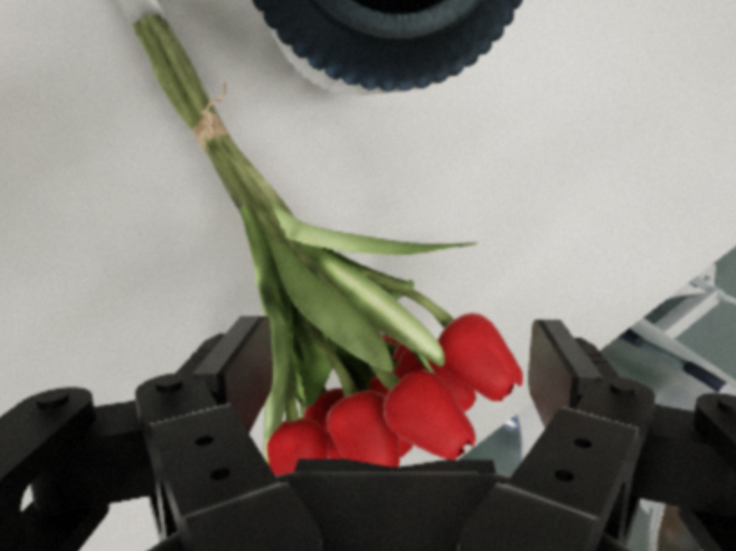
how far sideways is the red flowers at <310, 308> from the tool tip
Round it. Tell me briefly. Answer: Best guess: 0.05 m to the left.
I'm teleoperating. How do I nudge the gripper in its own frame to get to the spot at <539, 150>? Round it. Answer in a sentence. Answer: Shift 0.09 m to the right, 0.04 m up and 0.25 m forward.
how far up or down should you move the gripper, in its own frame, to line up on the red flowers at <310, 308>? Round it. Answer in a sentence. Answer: The gripper's vertical error to the red flowers at <310, 308>, expressed in its own frame, is 0.03 m down.
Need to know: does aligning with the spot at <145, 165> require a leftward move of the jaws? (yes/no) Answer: yes
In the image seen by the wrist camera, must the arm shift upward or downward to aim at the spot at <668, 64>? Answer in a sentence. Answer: The gripper should go up.
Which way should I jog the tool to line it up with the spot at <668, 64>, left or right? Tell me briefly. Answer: Right.
